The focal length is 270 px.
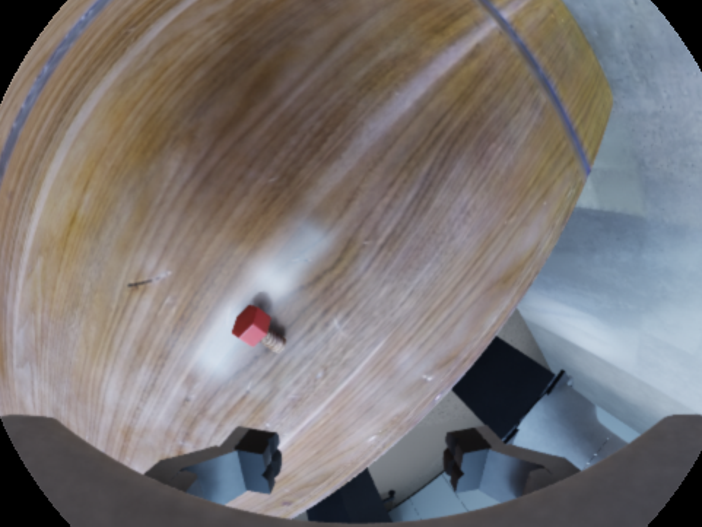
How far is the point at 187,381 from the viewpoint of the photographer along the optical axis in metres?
0.17

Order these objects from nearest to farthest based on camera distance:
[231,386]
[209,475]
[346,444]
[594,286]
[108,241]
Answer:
[209,475], [108,241], [231,386], [346,444], [594,286]

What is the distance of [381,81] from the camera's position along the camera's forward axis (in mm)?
154

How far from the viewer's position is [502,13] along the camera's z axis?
0.16 meters

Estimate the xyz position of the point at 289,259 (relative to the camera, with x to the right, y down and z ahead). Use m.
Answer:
(-0.039, -0.003, 0.168)

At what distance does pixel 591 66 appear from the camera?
0.21 meters

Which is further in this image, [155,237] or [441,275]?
[441,275]

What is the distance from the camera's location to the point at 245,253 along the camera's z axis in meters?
0.16

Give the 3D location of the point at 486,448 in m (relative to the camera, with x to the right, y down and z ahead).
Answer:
(0.040, 0.056, 0.060)

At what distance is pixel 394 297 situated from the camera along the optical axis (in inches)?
7.67

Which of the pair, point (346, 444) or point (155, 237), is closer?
point (155, 237)

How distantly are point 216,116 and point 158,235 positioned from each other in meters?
0.08

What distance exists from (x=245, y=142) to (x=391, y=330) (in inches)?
6.57

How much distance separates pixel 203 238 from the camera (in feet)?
0.49

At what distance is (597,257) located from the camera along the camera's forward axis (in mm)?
573

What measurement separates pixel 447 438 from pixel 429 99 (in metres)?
0.20

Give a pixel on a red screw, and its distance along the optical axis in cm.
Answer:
[247,324], 14.9 cm

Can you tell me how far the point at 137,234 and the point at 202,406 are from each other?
0.14 m
